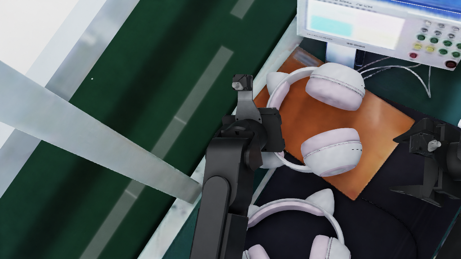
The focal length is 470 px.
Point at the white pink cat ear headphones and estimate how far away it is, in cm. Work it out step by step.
Pixel: (331, 90)
Edge pixels: (267, 86), (365, 86)
Span in the image = 365 - 267 = 98 px
True span ~ 17.7 cm
Distance = focal length * true span / span in the image = 470 * 17.7 / 98 = 84.9 cm
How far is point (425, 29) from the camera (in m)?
0.761
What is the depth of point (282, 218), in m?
0.867
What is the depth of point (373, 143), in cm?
86.1
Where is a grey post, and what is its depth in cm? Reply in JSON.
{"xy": [70, 135], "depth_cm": 46.9}
